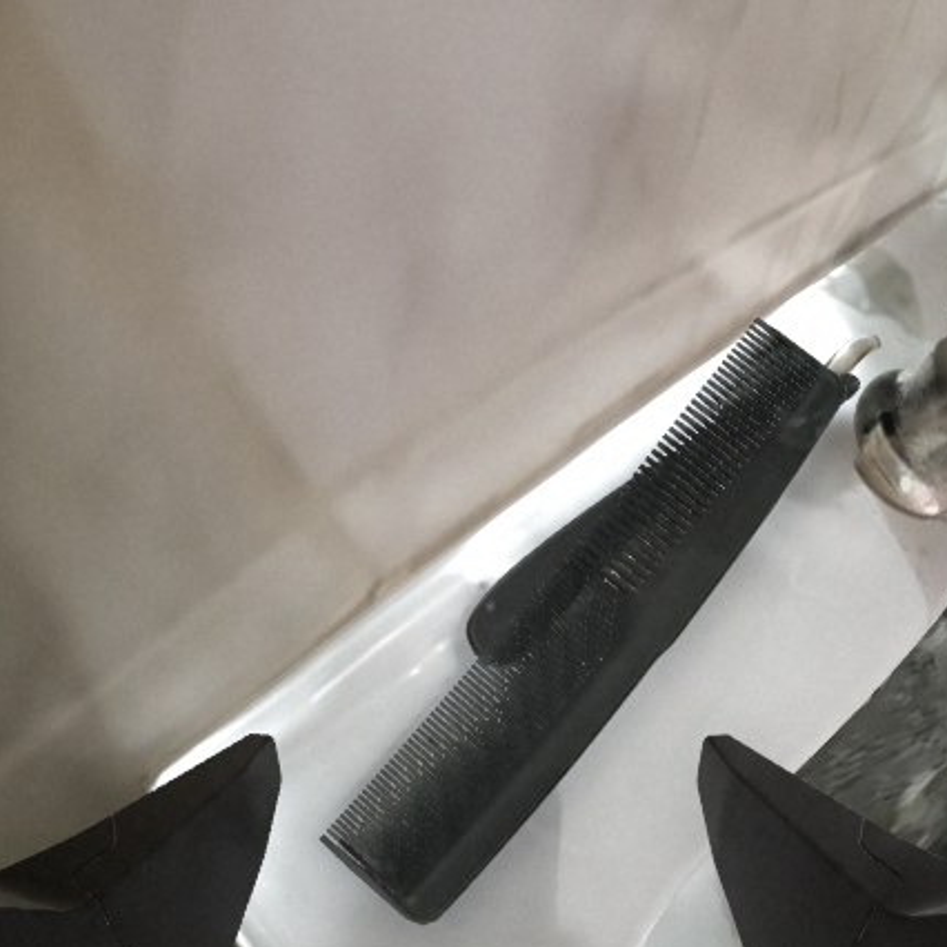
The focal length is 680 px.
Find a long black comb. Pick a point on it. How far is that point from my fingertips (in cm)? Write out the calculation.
Where the fingertips would meet: at (488, 768), depth ≈ 10.9 cm
Long black comb: at (416, 839), depth ≈ 13.6 cm
Forward = object depth − fingertip depth = 13.6 − 10.9 = 2.7 cm
Right of the fingertips ≈ -1.6 cm
Down from the fingertips ≈ 2.7 cm
Straight-line distance = √(forward² + right² + down²) = √(2.7² + (-1.6)² + 2.7²) = 4.1 cm
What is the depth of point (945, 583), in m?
0.15
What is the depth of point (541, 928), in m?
0.13
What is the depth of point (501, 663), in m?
0.15
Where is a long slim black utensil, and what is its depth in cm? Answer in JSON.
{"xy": [512, 592], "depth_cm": 15.3}
